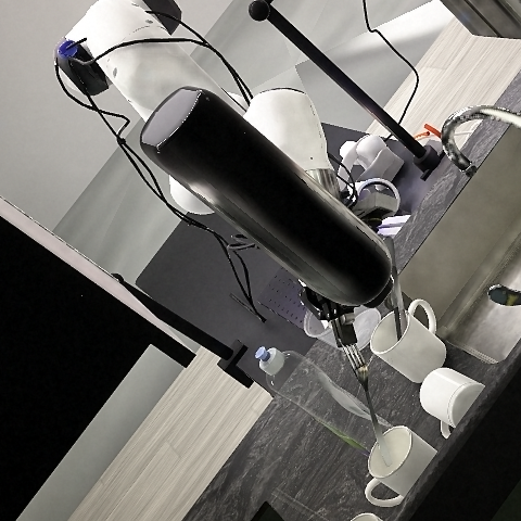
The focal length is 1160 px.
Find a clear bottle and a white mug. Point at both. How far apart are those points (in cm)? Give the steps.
Clear bottle: at (334, 415), depth ≈ 156.1 cm
White mug: at (413, 360), depth ≈ 168.5 cm
Difference across the image ≈ 12.8 cm
Depth difference = 168.5 − 156.1 = 12.4 cm
Total distance = √(difference across the image² + depth difference²) = √(12.8² + 12.4²) = 17.8 cm
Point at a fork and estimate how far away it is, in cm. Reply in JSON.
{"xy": [360, 372], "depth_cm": 150.6}
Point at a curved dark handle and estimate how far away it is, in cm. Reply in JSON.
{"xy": [498, 295], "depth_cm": 154.9}
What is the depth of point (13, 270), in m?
1.135
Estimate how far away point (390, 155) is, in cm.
237.1
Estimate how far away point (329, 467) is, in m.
1.767
